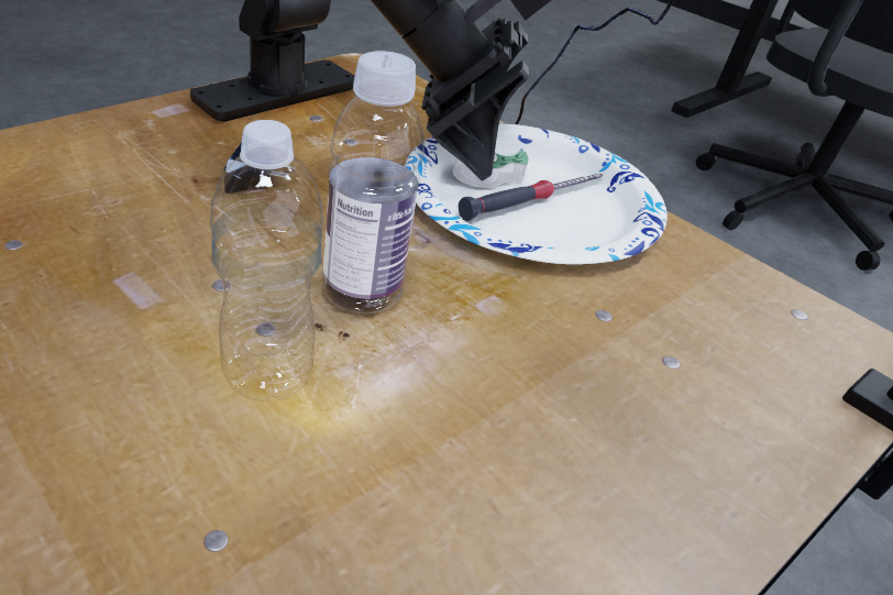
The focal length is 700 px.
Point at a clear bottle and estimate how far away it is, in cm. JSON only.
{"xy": [279, 228], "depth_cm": 38.2}
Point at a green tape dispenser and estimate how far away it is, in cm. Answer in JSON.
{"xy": [508, 168], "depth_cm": 70.7}
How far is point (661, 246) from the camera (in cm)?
66.1
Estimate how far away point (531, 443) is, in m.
0.470
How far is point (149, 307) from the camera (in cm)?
54.1
